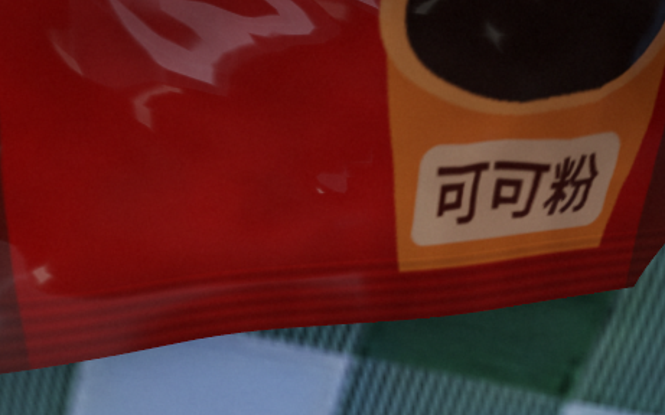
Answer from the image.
How far is the surface at (557,131) from me, looking through this camera? (in mm) Reply in plain English.
=> That's 80 mm.
What depth would a depth sensor at the camera report for the surface at (592,82)? (in mm) Reply in plain English.
=> 77 mm from the camera.
What's farther from the viewpoint: the surface at (512,52) or the surface at (618,288)? Reply in plain English.
=> the surface at (618,288)
